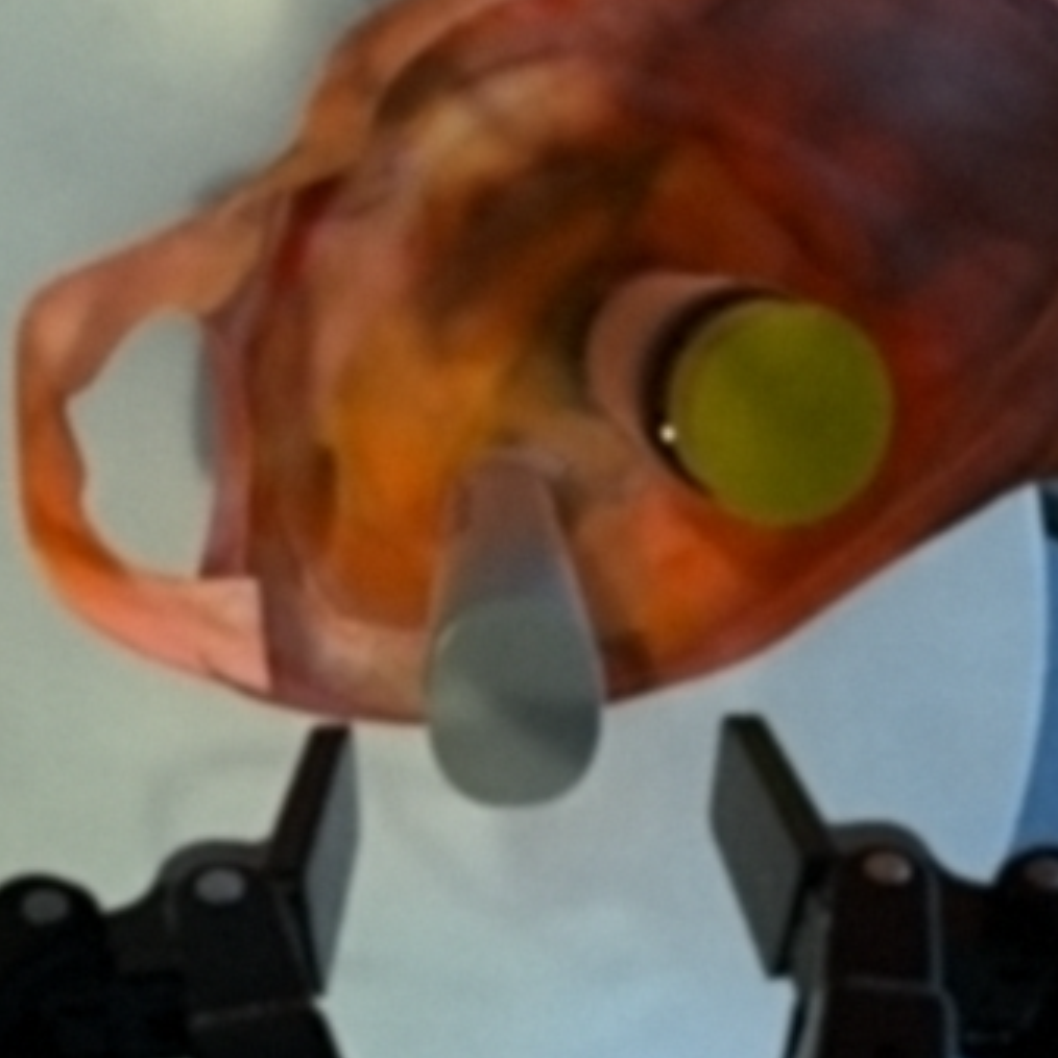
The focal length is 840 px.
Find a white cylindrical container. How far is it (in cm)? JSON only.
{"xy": [514, 511], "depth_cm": 18.5}
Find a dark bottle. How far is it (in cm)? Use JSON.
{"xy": [655, 333], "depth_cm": 16.5}
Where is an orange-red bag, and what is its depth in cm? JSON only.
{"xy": [593, 79], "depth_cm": 22.7}
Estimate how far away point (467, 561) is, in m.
0.158
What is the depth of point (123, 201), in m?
0.234
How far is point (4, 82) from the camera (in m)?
0.225
